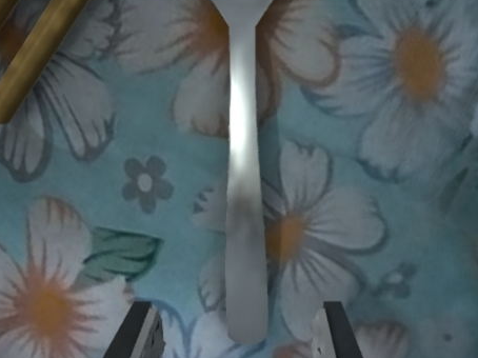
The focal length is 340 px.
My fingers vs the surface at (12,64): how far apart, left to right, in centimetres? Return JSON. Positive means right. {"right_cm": -7.3}
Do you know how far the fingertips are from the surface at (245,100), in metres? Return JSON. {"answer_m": 0.062}
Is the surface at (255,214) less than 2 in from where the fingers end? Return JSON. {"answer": true}
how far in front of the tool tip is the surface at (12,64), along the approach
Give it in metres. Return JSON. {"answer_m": 0.047}
